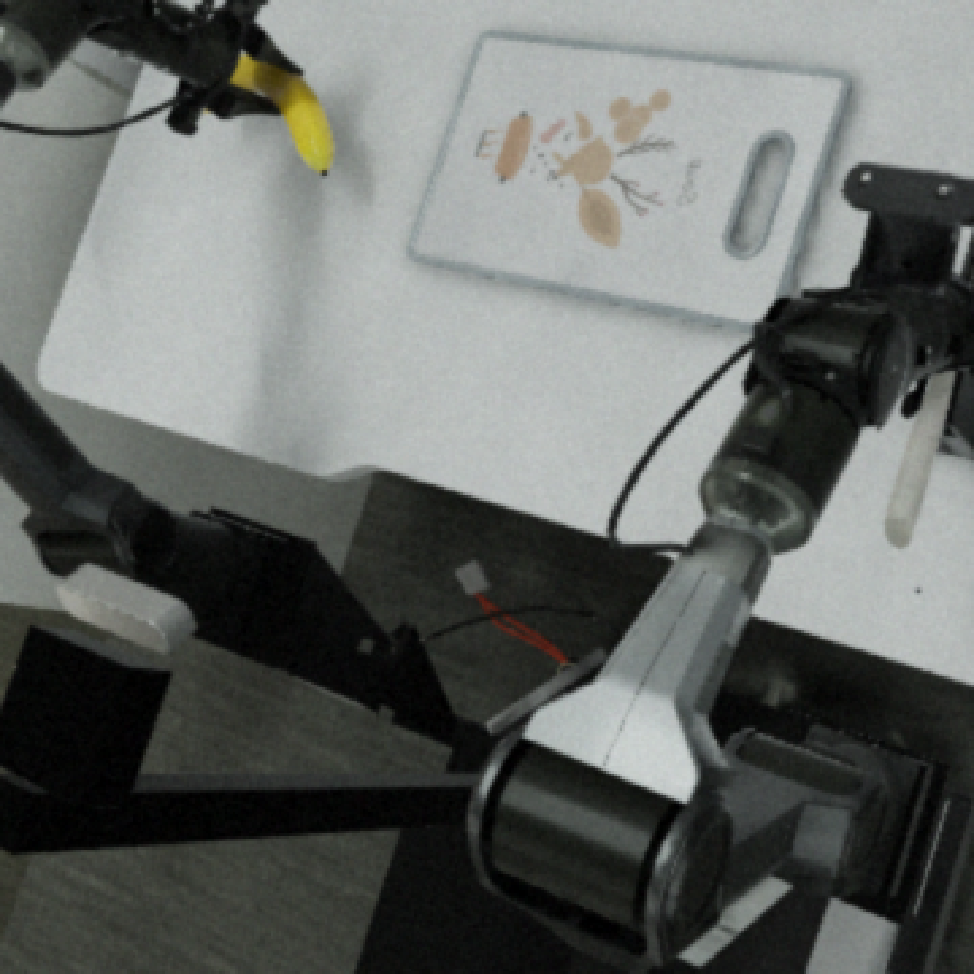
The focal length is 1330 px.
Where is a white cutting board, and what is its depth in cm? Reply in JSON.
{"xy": [601, 188], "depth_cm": 112.9}
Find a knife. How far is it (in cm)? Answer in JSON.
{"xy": [907, 518], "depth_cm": 82.9}
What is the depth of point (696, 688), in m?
0.544
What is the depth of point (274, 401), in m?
1.239
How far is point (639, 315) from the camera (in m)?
1.103
